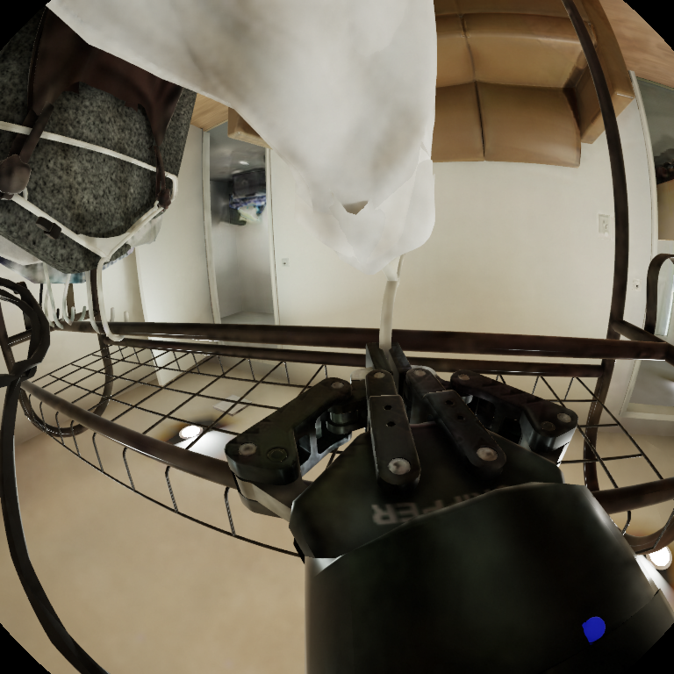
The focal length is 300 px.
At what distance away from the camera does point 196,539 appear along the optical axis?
108.7cm

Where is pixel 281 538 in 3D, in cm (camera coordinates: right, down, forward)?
(-24.9, 90.1, 114.2)

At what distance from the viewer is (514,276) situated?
163.8 centimetres

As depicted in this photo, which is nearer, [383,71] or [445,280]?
[383,71]

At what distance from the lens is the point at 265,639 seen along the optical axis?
0.664 meters

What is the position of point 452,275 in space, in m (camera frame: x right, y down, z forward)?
(0.739, -0.396, 1.830)

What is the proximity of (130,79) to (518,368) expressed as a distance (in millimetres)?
603

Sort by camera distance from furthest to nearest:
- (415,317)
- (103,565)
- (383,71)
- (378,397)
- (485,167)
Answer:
1. (415,317)
2. (485,167)
3. (103,565)
4. (378,397)
5. (383,71)

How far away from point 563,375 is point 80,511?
2090 millimetres

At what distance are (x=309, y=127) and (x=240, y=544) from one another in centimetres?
148.2

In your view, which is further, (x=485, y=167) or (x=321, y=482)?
(x=485, y=167)

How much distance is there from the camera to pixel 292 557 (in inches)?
41.00

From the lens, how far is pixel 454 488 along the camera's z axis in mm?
70

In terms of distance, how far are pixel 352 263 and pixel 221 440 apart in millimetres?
2048

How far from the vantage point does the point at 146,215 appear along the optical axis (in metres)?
0.356

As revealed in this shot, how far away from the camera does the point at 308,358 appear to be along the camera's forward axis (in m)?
0.364

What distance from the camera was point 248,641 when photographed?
64.8cm

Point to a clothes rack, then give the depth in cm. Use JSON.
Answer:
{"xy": [574, 347], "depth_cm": 18.5}
